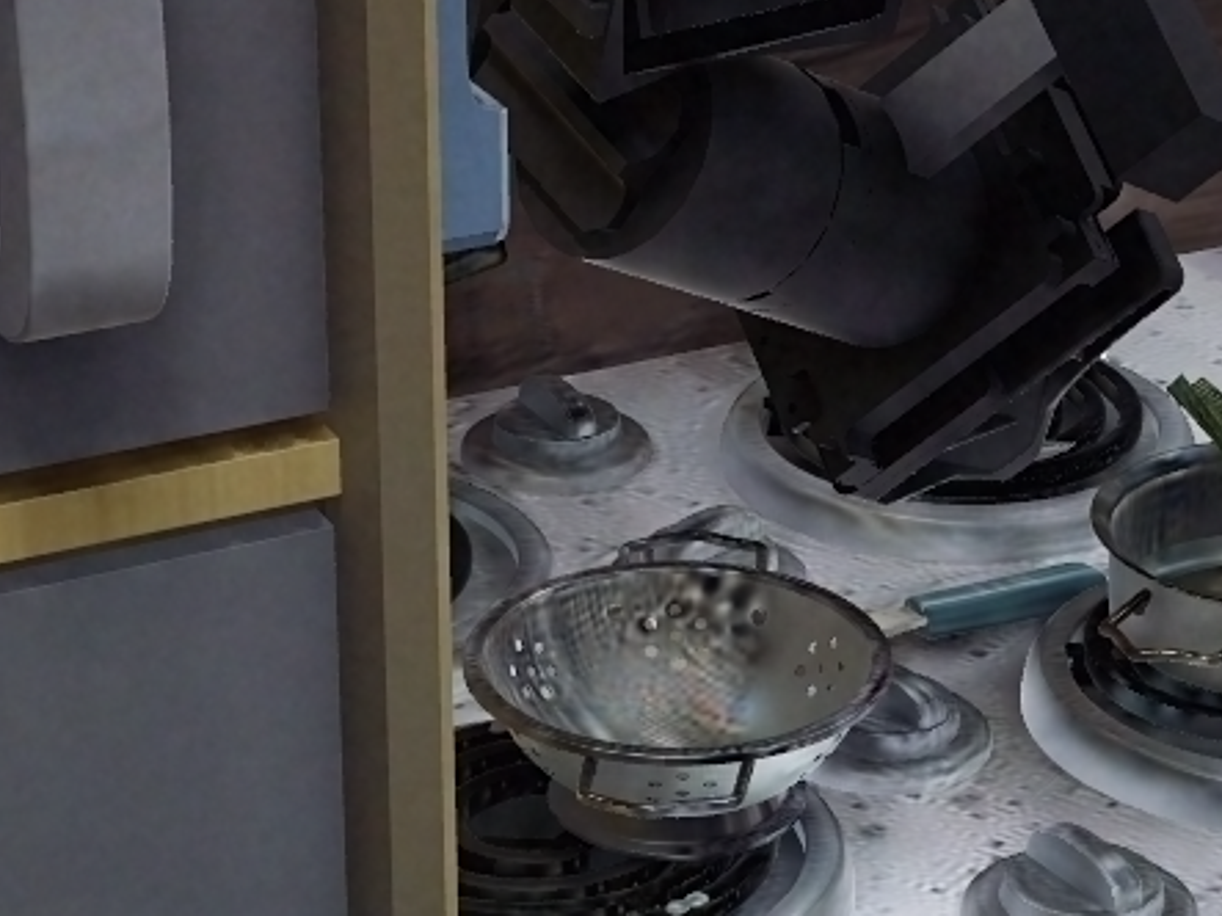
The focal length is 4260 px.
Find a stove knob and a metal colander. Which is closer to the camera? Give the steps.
Stove knob: at (553, 417), depth: about 120.5 cm
Metal colander: at (652, 718), depth: about 101.2 cm
Compare the depths: 101.2 < 120.5
Closer to the camera: metal colander
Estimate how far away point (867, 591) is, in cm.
113.7
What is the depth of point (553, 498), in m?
1.191
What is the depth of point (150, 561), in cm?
80.1
